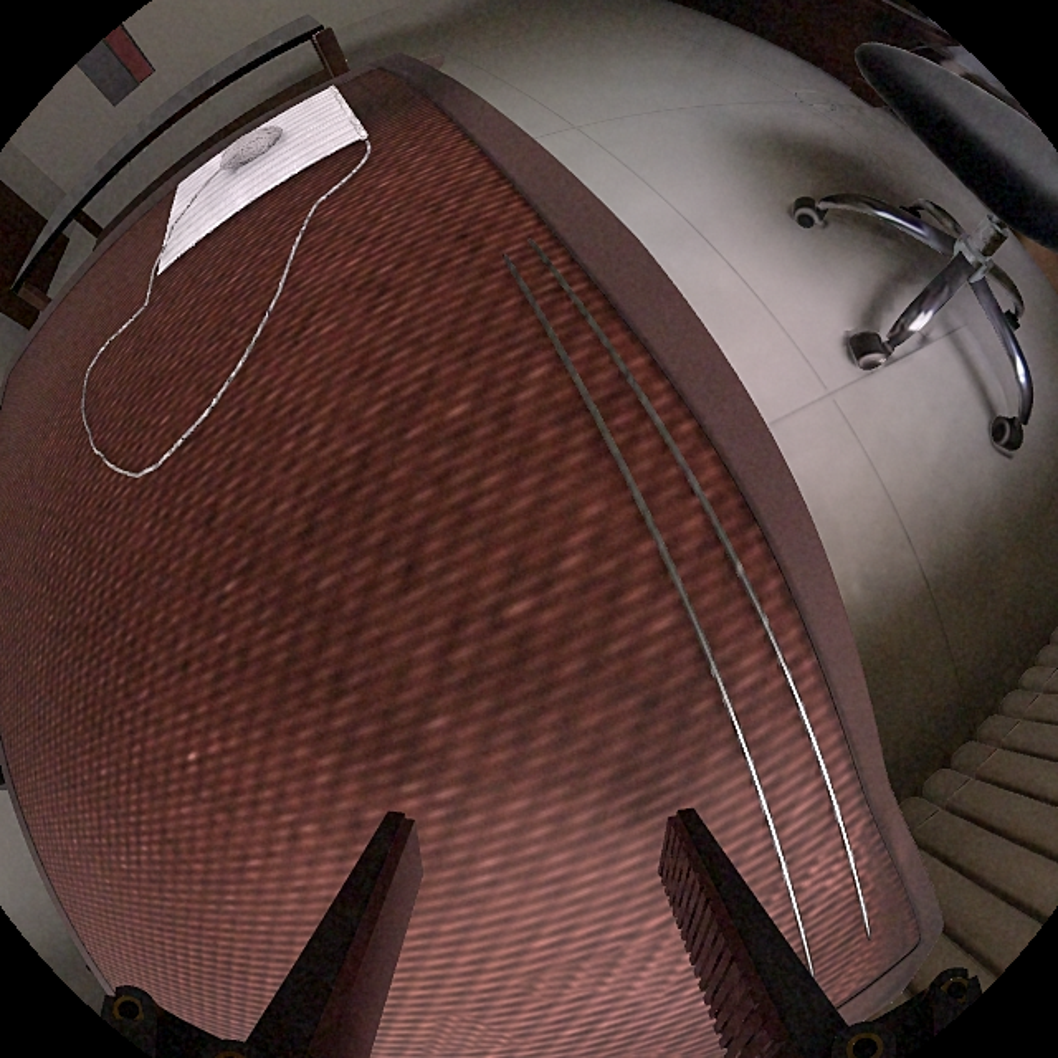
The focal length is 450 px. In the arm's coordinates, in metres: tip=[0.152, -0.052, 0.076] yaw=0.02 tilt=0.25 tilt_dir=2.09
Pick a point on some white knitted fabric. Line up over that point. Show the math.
White knitted fabric: pixel (309, 133)
Going straight down, the gripper lands at: (547, 815)
Offset right in the picture ≈ -0.167 m
Offset up in the picture ≈ 0.386 m
Picture right, in the arm's axes = (cos(yaw), sin(yaw)) = (cos(0.02), sin(0.02)) = (1.000, 0.020)
Picture up, in the arm's axes = (-sin(yaw), cos(yaw)) = (-0.020, 1.000)
Move = offset right × picture right + offset up × picture up = -0.167 × (1.000, 0.020) + 0.386 × (-0.020, 1.000) = (-0.175, 0.383) m
Goal = tip + move = (0.152, -0.052) + (-0.175, 0.383) = (-0.023, 0.331) m
Length of the move = √((-0.175)² + 0.383²) = 0.421 m
Lined up to begin with (within 0.02 m)? 0.421 ≥ 0.02, so no
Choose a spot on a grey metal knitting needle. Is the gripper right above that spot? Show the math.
Grey metal knitting needle: pixel (698, 625)
Going straight down, the gripper lands at: (547, 815)
Offset right in the picture ≈ 0.044 m
Offset up in the picture ≈ 0.059 m
Picture right, in the arm's axes = (cos(yaw), sin(yaw)) = (cos(0.02), sin(0.02)) = (1.000, 0.020)
Picture up, in the arm's axes = (-sin(yaw), cos(yaw)) = (-0.020, 1.000)
Move = offset right × picture right + offset up × picture up = 0.044 × (1.000, 0.020) + 0.059 × (-0.020, 1.000) = (0.043, 0.060) m
Goal = tip + move = (0.152, -0.052) + (0.043, 0.060) = (0.195, 0.008) m
Length of the move = √(0.043² + 0.060²) = 0.074 m
Lined up (within 0.02 m)? 0.074 ≥ 0.02, so no
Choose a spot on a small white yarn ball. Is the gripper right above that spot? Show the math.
Small white yarn ball: pixel (253, 139)
Going straight down, the gripper lands at: (547, 815)
Offset right in the picture ≈ -0.211 m
Offset up in the picture ≈ 0.385 m
Picture right, in the arm's axes = (cos(yaw), sin(yaw)) = (cos(0.02), sin(0.02)) = (1.000, 0.020)
Picture up, in the arm's axes = (-sin(yaw), cos(yaw)) = (-0.020, 1.000)
Move = offset right × picture right + offset up × picture up = -0.211 × (1.000, 0.020) + 0.385 × (-0.020, 1.000) = (-0.219, 0.381) m
Goal = tip + move = (0.152, -0.052) + (-0.219, 0.381) = (-0.067, 0.329) m
Length of the move = √((-0.219)² + 0.381²) = 0.439 m
Lined up (within 0.02 m)? 0.439 ≥ 0.02, so no
